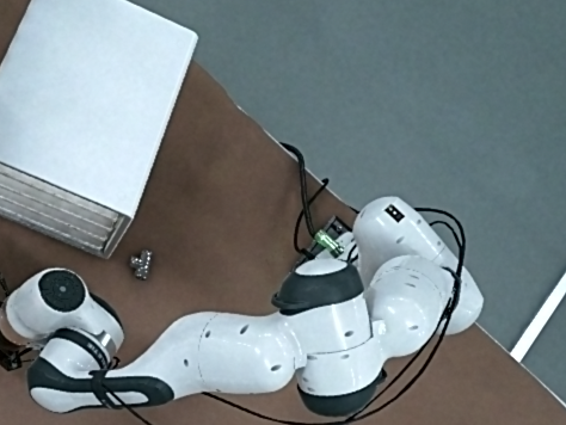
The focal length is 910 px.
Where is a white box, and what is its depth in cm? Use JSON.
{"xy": [68, 84], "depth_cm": 146.0}
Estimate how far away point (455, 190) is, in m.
2.852
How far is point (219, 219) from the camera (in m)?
1.811
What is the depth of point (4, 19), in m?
1.762
